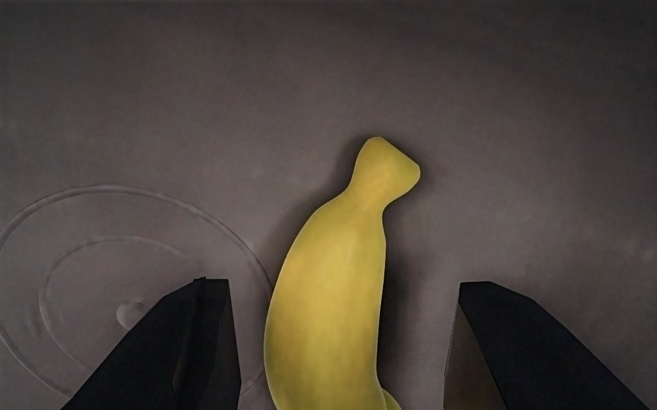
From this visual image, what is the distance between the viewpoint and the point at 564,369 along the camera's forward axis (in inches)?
2.27

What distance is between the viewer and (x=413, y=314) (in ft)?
0.320

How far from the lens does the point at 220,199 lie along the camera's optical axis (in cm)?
8.6

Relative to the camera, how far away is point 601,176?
0.084 m

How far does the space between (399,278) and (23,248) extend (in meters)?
0.075

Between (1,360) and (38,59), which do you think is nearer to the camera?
(38,59)

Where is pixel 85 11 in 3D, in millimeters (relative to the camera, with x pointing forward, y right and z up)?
(73, -38, 31)

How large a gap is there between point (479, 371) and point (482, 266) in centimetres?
3.4

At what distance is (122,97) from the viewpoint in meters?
0.078

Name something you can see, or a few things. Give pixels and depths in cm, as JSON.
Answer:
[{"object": "yellow banana", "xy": [339, 243], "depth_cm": 7.4}]

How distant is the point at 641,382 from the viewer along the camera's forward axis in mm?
98

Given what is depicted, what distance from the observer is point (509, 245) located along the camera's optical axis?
0.297ft

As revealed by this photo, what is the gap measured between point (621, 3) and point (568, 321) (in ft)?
0.208

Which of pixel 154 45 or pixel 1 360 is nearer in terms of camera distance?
pixel 154 45

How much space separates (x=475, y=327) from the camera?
0.214 ft

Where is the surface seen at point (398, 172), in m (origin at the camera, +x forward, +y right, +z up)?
(0.072, 0.011, 0.005)
